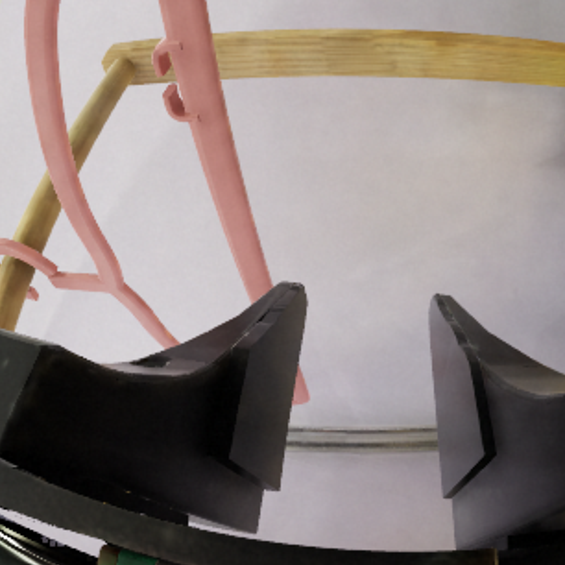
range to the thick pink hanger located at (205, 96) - 16cm
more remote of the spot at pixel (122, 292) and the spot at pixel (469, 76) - the spot at pixel (469, 76)
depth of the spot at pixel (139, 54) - 41cm
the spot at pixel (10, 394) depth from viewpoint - 4cm
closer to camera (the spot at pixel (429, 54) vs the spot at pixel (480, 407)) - the spot at pixel (480, 407)
